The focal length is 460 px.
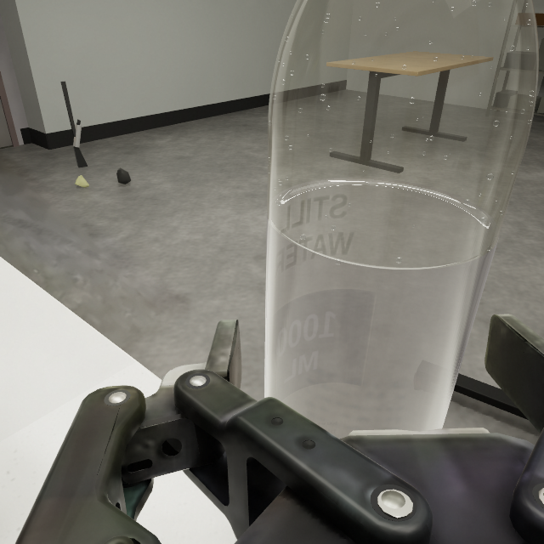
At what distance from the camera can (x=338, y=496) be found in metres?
0.073

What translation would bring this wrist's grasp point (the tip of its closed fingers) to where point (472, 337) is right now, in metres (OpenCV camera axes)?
(0.748, 0.237, 1.613)

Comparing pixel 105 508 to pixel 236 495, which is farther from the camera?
pixel 236 495

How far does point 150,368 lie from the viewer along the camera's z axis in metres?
1.609

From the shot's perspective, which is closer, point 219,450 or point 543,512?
point 543,512

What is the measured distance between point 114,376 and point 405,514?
319 millimetres

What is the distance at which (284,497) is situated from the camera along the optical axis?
0.081 meters

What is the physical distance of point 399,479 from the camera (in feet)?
0.248

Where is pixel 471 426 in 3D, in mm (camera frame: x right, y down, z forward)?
(613, 474, 1408)

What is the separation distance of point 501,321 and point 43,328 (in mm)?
375

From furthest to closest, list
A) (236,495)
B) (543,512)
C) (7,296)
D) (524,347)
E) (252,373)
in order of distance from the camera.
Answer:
(252,373) → (7,296) → (524,347) → (236,495) → (543,512)

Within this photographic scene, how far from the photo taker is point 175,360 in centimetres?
164.5

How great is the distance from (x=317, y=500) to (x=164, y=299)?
6.450 feet

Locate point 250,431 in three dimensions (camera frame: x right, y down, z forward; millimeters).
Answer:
(-4, 31, 88)

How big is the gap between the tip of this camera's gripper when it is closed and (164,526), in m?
0.171

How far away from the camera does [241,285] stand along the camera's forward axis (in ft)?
6.866

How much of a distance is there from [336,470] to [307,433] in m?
0.010

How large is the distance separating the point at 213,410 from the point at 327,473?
0.033 metres

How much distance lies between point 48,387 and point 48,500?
29.7 cm

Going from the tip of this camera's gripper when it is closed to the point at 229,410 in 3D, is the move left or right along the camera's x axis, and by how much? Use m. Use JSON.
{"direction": "left", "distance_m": 0.041}

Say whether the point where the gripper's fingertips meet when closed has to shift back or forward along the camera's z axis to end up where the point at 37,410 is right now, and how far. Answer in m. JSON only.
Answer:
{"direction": "forward", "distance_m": 0.150}

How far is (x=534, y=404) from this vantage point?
131 mm

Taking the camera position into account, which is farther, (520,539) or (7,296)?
(7,296)

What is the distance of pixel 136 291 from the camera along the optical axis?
6.683 ft

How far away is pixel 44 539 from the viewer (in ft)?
0.230

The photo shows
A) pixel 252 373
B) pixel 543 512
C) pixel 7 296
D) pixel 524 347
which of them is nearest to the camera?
pixel 543 512

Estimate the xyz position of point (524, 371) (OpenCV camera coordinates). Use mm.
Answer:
(74, 29, 135)
